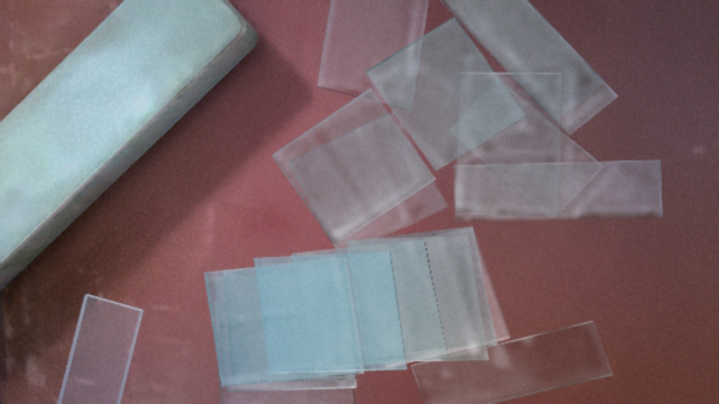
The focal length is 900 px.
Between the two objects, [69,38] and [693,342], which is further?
[69,38]

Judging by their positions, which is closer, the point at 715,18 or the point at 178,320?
the point at 715,18

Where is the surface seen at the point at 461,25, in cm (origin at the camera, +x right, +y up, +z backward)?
(4.4, 7.7, -39.0)

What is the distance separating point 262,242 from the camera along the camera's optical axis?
40.0 centimetres

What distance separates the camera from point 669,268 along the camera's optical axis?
14.85 inches

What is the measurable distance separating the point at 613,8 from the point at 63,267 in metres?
0.27

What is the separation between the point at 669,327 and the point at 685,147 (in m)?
0.07

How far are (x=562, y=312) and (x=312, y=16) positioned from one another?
16.8 cm

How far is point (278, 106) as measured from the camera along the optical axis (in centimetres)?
40.1

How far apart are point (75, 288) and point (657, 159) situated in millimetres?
263

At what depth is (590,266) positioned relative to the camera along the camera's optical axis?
38.2 cm

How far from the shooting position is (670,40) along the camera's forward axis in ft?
1.24

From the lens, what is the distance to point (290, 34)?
0.40 m

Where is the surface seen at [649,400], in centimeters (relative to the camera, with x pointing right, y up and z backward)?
(12.1, -8.3, -37.7)

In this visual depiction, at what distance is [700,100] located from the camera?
37.7 cm

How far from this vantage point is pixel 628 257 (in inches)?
14.94
